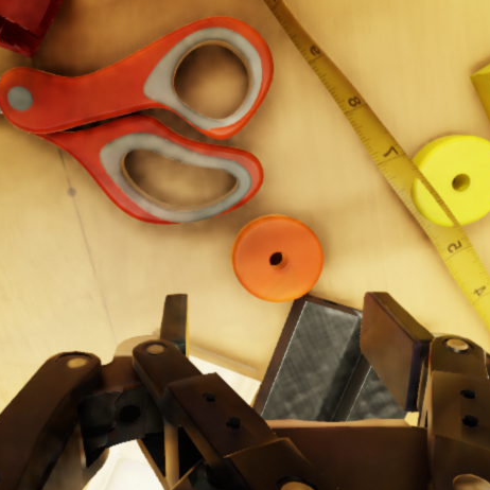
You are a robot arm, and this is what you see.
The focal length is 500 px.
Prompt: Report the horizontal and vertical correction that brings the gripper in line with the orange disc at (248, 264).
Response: left: 0.3 cm / up: 0.4 cm

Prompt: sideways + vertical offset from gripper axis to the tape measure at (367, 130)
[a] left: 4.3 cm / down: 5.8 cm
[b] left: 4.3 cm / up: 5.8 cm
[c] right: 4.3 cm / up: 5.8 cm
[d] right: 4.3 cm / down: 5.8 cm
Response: [c]

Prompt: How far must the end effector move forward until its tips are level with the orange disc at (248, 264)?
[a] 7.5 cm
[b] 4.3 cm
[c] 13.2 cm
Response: [b]

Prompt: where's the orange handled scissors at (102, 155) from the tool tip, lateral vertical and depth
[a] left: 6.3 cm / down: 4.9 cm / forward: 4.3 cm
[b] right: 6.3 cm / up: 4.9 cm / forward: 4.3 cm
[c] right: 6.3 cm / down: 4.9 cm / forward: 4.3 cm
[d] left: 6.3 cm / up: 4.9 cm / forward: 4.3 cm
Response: [d]

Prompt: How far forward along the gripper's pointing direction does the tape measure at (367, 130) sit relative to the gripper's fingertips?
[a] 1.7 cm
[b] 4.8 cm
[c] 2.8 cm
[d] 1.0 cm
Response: [b]

